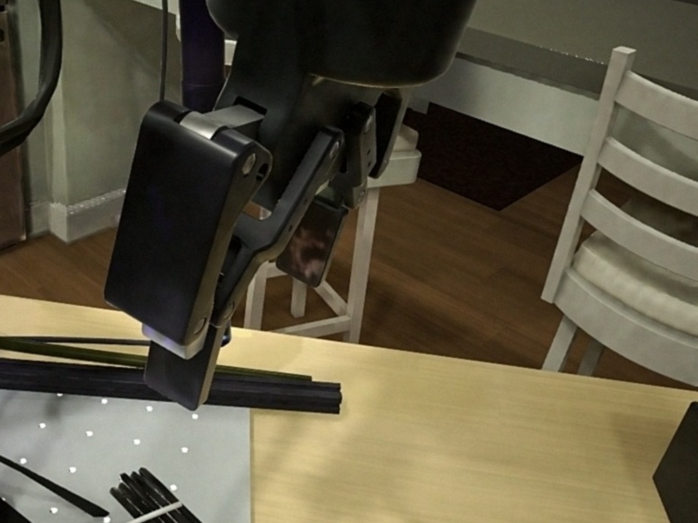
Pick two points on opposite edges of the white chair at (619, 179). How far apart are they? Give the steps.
Actual size ≈ 44.5 cm
Edge pixels: (619, 46), (619, 354)
Size in pixels = 354 − 46 = 308 px
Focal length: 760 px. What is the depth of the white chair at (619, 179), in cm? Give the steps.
Depth = focal length × actual size ÷ size in pixels = 760 × 44.5 ÷ 308 = 109.8 cm
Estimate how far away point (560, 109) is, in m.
1.138
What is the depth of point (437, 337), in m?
2.064
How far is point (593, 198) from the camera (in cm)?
109.8
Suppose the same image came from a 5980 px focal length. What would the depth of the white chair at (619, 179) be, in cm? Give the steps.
Depth = focal length × actual size ÷ size in pixels = 5980 × 44.5 ÷ 308 = 864.0 cm
